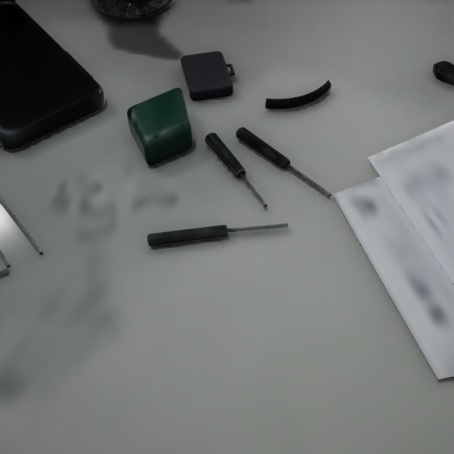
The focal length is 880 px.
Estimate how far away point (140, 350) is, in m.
0.450
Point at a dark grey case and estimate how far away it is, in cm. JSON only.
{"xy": [208, 78], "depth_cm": 59.8}
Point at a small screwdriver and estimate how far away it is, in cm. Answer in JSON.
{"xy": [216, 147], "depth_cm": 55.0}
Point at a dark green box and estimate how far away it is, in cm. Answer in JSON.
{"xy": [152, 124], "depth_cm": 54.5}
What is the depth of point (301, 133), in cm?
56.9
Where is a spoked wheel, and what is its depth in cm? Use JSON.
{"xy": [101, 10], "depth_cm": 67.3}
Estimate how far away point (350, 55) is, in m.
0.629
